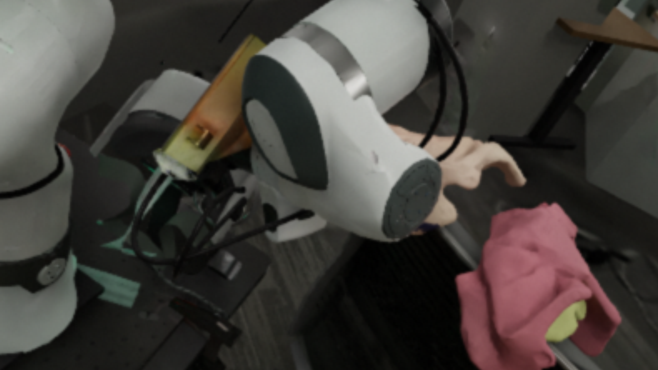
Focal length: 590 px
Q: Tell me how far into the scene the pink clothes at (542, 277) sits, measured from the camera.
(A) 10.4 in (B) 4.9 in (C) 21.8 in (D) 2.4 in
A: C
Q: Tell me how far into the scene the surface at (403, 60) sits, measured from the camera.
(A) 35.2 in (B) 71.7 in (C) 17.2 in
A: C
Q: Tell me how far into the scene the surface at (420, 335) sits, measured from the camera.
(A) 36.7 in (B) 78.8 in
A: A
